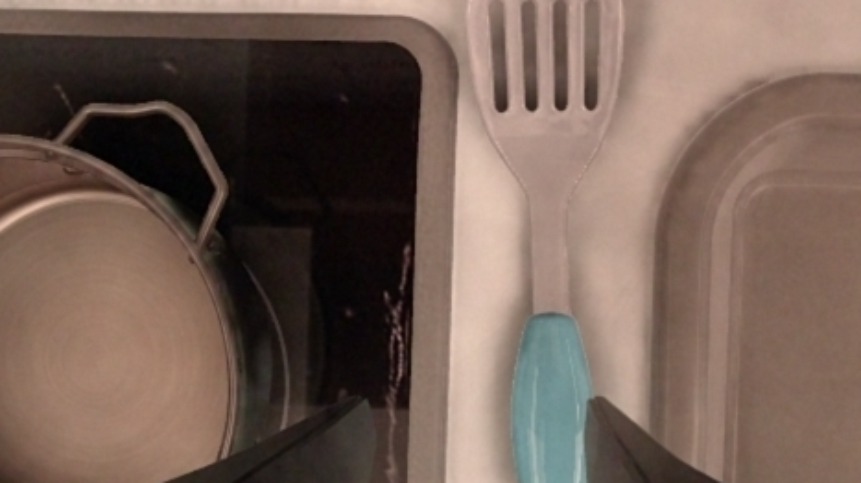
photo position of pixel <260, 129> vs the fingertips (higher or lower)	Higher.
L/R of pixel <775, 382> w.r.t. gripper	Right.
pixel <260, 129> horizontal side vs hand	Left.
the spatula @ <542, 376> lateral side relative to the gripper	Right.
